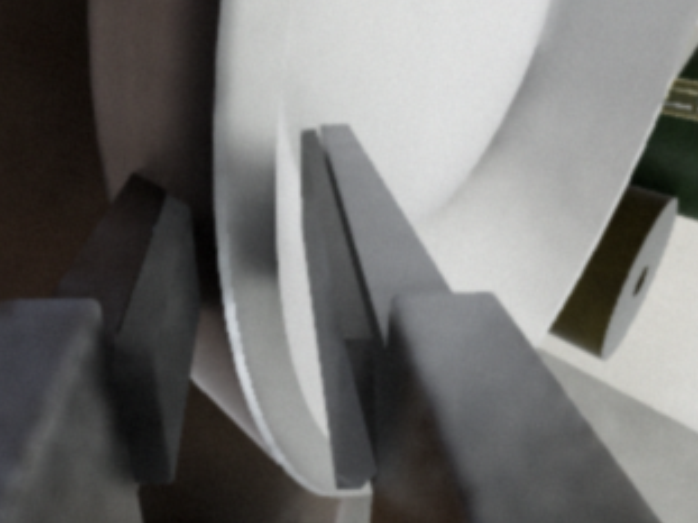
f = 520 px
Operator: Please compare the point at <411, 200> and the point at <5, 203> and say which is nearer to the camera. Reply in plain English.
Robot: The point at <5, 203> is closer to the camera.
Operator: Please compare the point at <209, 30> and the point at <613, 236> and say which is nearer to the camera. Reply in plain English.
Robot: The point at <209, 30> is closer to the camera.
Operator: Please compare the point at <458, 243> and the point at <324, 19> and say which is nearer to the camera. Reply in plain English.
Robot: The point at <324, 19> is closer to the camera.
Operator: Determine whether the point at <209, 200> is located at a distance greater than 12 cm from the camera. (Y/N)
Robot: N
